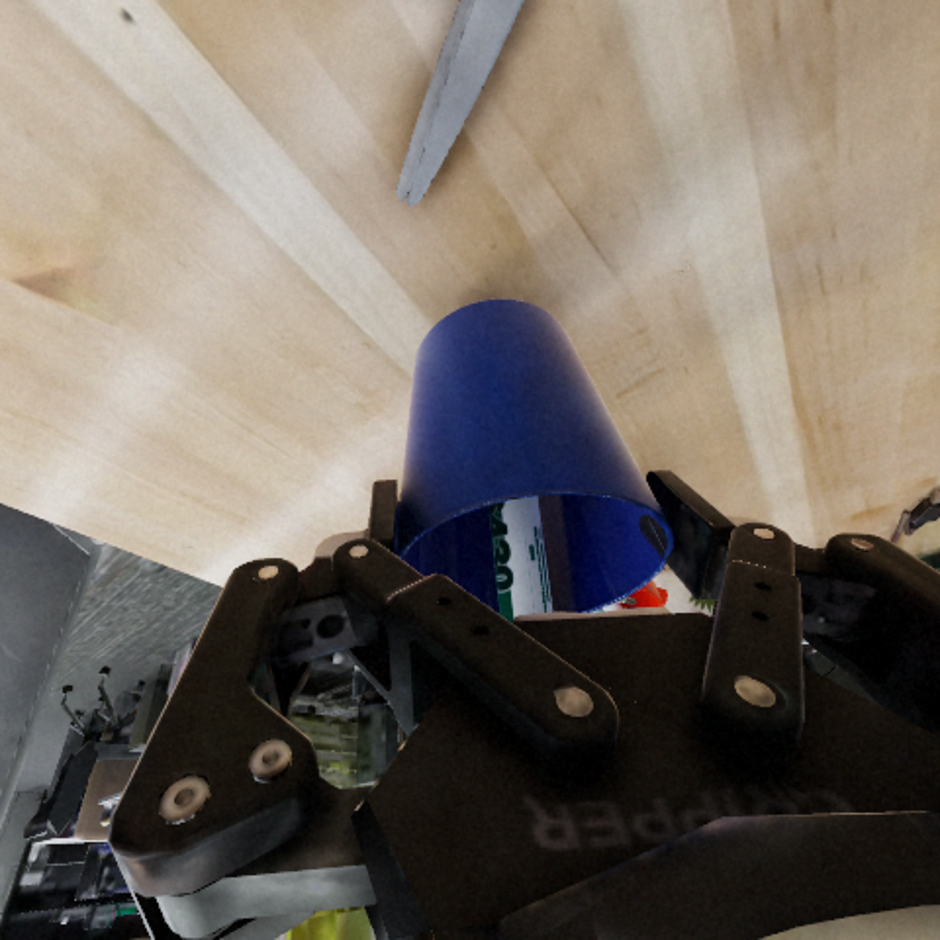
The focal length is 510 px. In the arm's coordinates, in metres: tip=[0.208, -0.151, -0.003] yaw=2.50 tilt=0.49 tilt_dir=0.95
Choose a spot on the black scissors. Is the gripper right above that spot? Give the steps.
Black scissors: pixel (445, 98)
Going straight down, the gripper lands at: (509, 457)
Offset right in the picture ≈ -0.018 m
Offset up in the picture ≈ 0.085 m
Picture right, in the arm's axes = (cos(yaw), sin(yaw)) = (cos(2.50), sin(2.50)) = (-0.801, 0.598)
Picture up, in the arm's axes = (-sin(yaw), cos(yaw)) = (-0.598, -0.801)
Move = offset right × picture right + offset up × picture up = -0.018 × (-0.801, 0.598) + 0.085 × (-0.598, -0.801) = (-0.036, -0.079) m
Target = tip + move = (0.208, -0.151) + (-0.036, -0.079) = (0.172, -0.230) m
Length of the move = √((-0.036)² + (-0.079)²) = 0.087 m
Lined up (within 0.02 m)? 0.087 ≥ 0.02, so no
